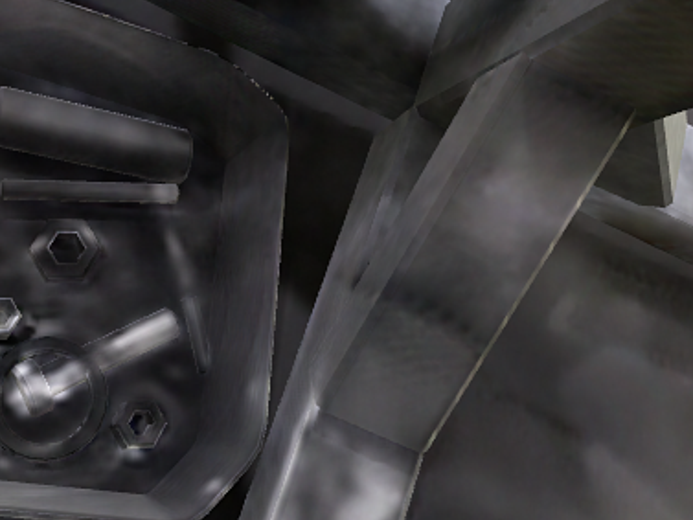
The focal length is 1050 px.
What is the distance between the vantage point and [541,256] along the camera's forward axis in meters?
0.245

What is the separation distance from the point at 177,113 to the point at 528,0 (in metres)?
0.117

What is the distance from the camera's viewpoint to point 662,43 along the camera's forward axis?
8.05 inches

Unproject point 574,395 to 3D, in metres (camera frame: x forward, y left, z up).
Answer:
(0.353, -0.075, -0.045)

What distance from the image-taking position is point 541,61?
23.1 cm

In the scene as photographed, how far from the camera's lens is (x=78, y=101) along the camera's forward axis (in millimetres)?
302

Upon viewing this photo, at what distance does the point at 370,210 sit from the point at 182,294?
6.1cm

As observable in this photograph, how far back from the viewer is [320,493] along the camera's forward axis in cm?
25.6

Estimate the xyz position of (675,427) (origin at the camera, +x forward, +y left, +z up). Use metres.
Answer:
(0.365, -0.112, -0.057)

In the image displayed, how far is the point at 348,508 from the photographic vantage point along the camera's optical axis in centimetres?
25.7

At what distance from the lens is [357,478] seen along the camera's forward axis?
0.851ft

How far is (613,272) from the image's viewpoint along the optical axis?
369mm

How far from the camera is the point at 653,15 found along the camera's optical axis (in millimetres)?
196

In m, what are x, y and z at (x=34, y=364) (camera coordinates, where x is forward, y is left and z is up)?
(0.274, 0.082, -0.027)
